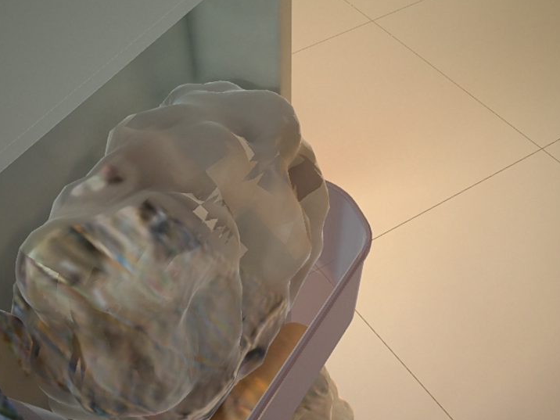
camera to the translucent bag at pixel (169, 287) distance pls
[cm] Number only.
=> 35.6
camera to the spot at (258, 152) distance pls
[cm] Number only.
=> 42.3
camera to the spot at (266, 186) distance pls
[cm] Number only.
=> 41.9
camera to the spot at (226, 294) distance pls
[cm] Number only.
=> 39.8
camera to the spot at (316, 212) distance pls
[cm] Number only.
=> 46.5
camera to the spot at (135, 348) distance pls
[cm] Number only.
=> 35.8
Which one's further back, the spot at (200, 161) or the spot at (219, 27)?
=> spot at (219, 27)
